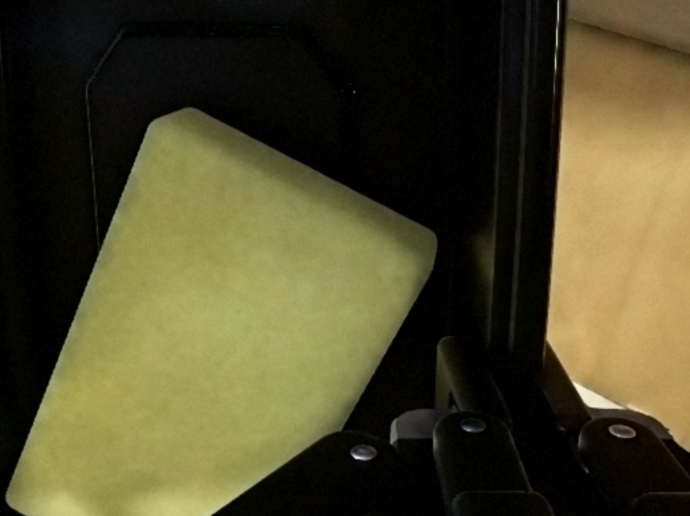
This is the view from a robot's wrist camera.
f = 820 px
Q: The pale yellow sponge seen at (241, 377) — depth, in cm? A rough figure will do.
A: Maybe 18 cm.
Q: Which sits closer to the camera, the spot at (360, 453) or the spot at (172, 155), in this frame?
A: The spot at (360, 453), I think.
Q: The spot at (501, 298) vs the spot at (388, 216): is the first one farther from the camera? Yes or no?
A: No
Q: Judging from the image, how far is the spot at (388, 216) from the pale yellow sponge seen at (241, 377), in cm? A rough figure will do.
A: My estimate is 5 cm.
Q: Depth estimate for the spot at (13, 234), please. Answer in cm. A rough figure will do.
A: I'd estimate 21 cm.
